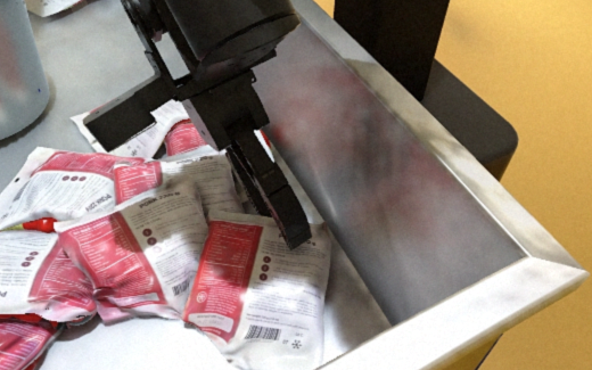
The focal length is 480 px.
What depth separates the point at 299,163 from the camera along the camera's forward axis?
58.9cm

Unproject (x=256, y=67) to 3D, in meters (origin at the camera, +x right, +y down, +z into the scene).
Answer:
(-0.047, -0.144, 0.612)

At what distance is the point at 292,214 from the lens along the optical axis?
0.455 meters

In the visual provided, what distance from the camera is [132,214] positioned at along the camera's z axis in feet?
1.690

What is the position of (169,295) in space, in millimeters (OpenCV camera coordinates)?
(-128, 113, 497)

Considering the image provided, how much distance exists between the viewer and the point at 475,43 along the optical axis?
6.171 feet

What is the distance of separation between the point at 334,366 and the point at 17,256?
0.395 metres

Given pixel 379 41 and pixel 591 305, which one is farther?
pixel 591 305

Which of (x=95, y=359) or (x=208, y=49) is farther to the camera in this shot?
(x=95, y=359)

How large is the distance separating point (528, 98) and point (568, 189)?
1.436 feet

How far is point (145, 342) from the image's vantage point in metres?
0.480

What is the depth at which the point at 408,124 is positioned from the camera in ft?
1.133

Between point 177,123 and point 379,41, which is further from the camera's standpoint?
point 379,41

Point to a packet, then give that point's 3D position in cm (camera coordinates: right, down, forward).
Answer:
(251, 262), at (-4.6, 8.1, 50.4)

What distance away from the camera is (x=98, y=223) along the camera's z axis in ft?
1.670

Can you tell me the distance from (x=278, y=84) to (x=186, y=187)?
0.156 metres

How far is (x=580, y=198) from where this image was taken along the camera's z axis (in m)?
1.327

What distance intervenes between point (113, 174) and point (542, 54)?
5.937 feet
